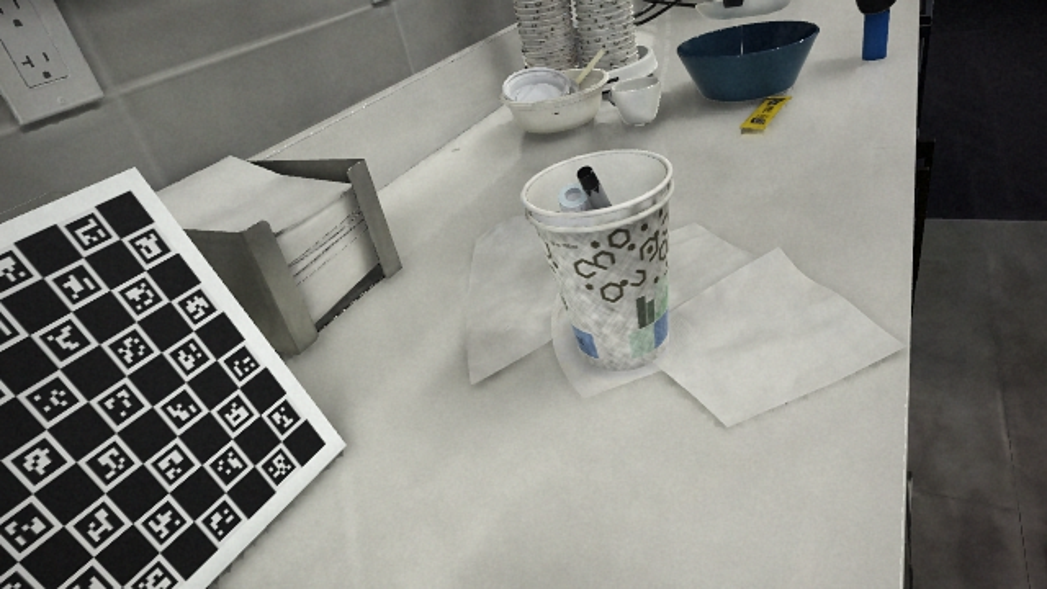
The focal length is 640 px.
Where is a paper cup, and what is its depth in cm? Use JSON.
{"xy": [627, 195], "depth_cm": 41.8}
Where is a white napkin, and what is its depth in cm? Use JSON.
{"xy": [750, 321], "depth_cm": 42.4}
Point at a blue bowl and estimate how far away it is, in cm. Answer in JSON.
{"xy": [751, 69], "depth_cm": 78.1}
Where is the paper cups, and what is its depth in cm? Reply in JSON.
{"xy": [604, 293], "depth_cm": 37.8}
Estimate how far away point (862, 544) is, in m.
0.283
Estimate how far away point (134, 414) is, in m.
0.326
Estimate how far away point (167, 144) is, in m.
0.602
